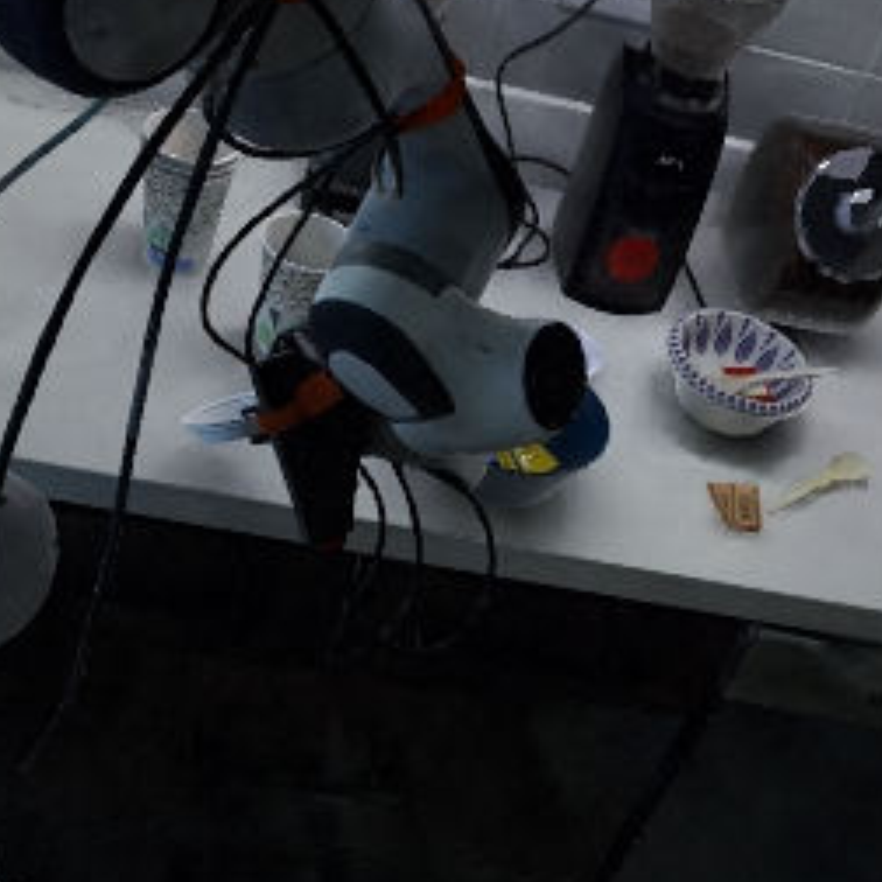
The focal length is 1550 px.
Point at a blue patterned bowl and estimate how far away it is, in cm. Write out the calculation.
Position in the image: (708, 334)
Edges: (676, 321), (808, 400)
Span in pixels = √((808 − 676)² + (400 − 321)²) = 154 px
Physical span ≈ 15.0 cm
Distance from the camera = focal length × physical span / span in pixels = 1550 × 15.0 / 154 = 151.0 cm
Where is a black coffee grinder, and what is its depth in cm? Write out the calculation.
Position in the image: (652, 127)
Edges: (589, 115), (716, 166)
Span in pixels = √((716 − 589)² + (166 − 115)²) = 137 px
Physical span ≈ 14.3 cm
Distance from the camera = focal length × physical span / span in pixels = 1550 × 14.3 / 137 = 161.8 cm
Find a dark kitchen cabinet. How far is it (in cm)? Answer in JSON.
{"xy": [285, 778], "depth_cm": 154.9}
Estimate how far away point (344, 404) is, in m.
1.096
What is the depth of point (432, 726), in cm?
153.7
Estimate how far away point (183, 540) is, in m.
1.338
